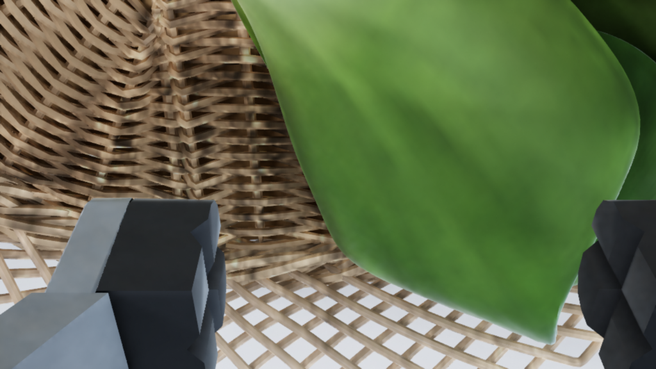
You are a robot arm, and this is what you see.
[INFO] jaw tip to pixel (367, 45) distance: 6.1 cm
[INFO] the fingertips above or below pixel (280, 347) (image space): above
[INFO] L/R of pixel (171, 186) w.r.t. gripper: left
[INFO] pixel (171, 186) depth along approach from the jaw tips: 9.1 cm
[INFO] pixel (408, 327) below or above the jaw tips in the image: below
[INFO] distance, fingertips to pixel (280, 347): 11.7 cm
